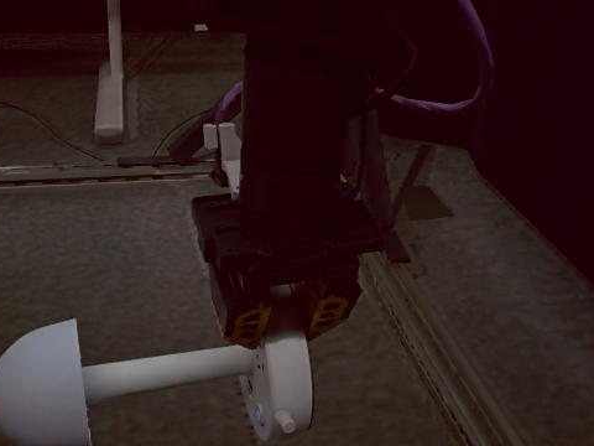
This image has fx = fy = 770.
range to the white desk lamp near (41, 385): 45.9 centimeters
camera depth of the spot at (458, 187): 142.7 centimeters
the spot at (521, 327) vs the spot at (317, 441) nearer camera: the spot at (317, 441)
camera range to the spot at (186, 259): 114.1 centimeters
the spot at (149, 331) depth (from camera): 97.7 centimeters
depth of the spot at (567, 228): 118.9 centimeters
d(the white desk lamp near (41, 385), the spot at (149, 331)): 52.1 centimeters
